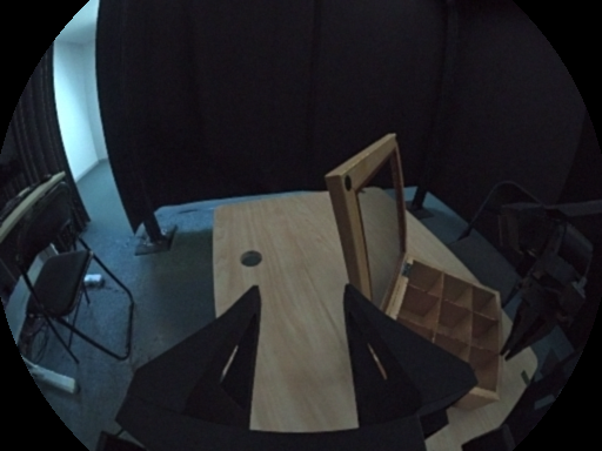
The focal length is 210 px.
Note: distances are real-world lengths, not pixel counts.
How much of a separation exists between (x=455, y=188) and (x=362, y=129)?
98.7 cm

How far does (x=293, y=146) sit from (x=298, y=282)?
1.17 m

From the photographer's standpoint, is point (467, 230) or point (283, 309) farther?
point (467, 230)

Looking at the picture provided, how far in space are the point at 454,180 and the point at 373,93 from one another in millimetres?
1031

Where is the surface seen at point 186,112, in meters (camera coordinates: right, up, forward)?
(-0.723, 0.715, 1.075)

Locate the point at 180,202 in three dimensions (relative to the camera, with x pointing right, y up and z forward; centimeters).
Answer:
(-88.1, 16.8, 138.0)

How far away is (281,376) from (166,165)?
1442 mm

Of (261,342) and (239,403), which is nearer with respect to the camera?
(239,403)

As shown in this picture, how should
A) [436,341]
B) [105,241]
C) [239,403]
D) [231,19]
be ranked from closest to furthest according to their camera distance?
[239,403] → [436,341] → [231,19] → [105,241]

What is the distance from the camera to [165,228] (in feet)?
4.65

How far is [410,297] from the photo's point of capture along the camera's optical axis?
32.4 cm

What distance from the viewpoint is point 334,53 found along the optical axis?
1.03 m

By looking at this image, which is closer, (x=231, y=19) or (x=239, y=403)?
(x=239, y=403)

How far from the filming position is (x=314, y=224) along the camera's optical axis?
561mm

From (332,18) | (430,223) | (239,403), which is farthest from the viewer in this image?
(430,223)

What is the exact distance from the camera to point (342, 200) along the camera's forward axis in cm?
13.6

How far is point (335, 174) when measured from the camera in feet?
0.43

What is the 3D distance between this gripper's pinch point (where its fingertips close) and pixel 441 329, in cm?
36.2

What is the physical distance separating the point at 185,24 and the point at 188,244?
1.46m

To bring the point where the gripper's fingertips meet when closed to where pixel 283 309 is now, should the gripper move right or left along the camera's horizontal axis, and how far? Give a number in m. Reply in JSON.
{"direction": "left", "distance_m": 0.031}

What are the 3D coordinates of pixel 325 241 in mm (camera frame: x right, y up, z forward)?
(58, -38, 510)

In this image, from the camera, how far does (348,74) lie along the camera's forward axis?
1126 millimetres

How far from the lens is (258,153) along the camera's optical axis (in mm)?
1342

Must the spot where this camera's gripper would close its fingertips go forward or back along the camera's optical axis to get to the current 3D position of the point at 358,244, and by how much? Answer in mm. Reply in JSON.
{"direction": "forward", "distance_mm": 46}

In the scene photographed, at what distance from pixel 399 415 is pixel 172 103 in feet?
4.98

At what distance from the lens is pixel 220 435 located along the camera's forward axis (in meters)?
0.03

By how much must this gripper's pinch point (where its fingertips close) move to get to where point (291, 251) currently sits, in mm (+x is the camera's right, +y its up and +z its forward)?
(-23, -23, 367)
